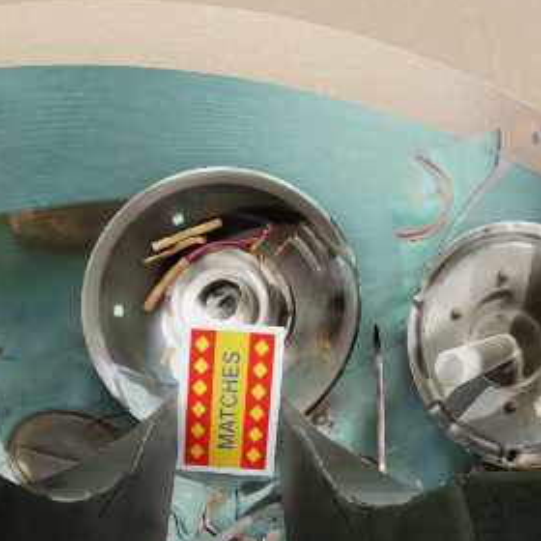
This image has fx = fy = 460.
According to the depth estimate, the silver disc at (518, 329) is 18.6 centimetres from the camera.
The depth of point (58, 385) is 22.6 centimetres.
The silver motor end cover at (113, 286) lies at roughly 22.9 centimetres from the camera.
